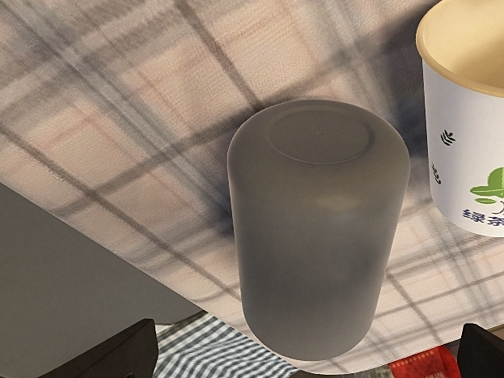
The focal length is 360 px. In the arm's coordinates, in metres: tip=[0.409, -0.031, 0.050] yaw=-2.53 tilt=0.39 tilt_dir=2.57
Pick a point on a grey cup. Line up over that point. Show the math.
Grey cup: pixel (303, 230)
Where the gripper would land: (294, 262)
Error right in the picture ≈ 0.003 m
Error up in the picture ≈ 0.017 m
Picture right, in the arm's axes = (cos(yaw), sin(yaw)) = (cos(-2.53), sin(-2.53)) = (-0.819, -0.574)
Picture up, in the arm's axes = (-sin(yaw), cos(yaw)) = (0.574, -0.819)
Move = error right * picture right + error up * picture up = 0.003 * (-0.819, -0.574) + 0.017 * (0.574, -0.819) = (0.007, -0.016) m
Goal = tip + move = (0.409, -0.031) + (0.007, -0.016) = (0.416, -0.047) m
Length of the move = sqrt(0.007^2 + (-0.016)^2) = 0.017 m
Lined up to begin with (within 0.02 m)? 0.017 < 0.02, so yes
